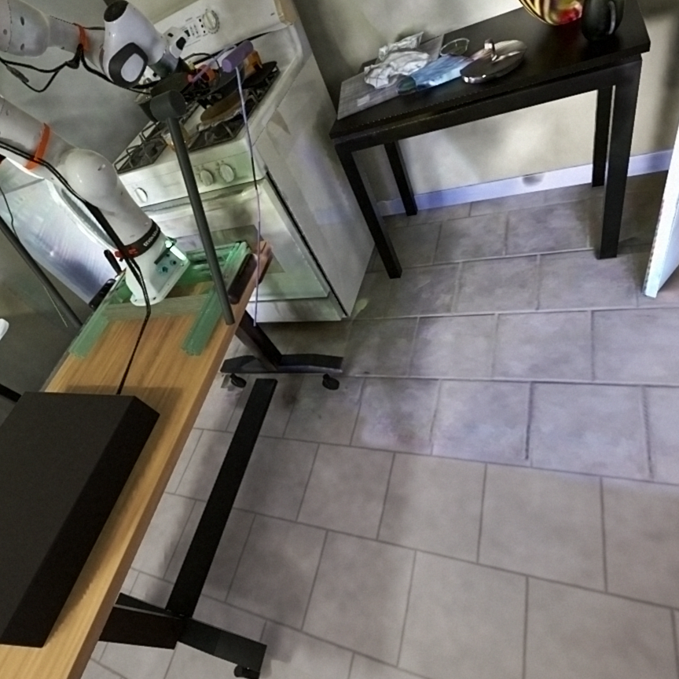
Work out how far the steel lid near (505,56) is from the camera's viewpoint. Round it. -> 4ft
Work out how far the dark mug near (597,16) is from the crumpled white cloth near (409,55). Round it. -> 2ft
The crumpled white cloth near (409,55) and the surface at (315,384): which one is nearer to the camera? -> The crumpled white cloth near (409,55)
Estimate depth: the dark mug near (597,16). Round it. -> 4ft
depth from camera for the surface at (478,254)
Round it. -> 6ft
